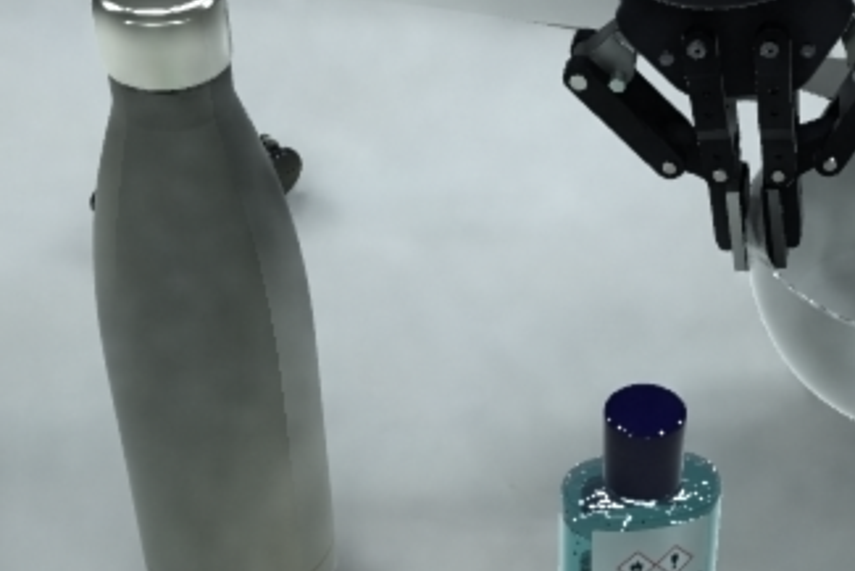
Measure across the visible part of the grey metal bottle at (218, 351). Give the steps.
Real size ≈ 6.8 cm
Endpoints: (105, 368), (315, 338)
Apparent size = √((315 − 105)² + (368 − 338)²) = 212 px
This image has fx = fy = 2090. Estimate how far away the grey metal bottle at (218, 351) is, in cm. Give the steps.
Distance from the camera = focal length × real size ÷ apparent size = 2090 × 6.8 ÷ 212 = 67.0 cm
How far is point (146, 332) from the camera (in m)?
0.656
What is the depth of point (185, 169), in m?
0.625
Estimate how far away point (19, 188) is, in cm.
95.8
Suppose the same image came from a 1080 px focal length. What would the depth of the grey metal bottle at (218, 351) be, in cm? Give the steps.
Distance from the camera = focal length × real size ÷ apparent size = 1080 × 6.8 ÷ 212 = 34.6 cm
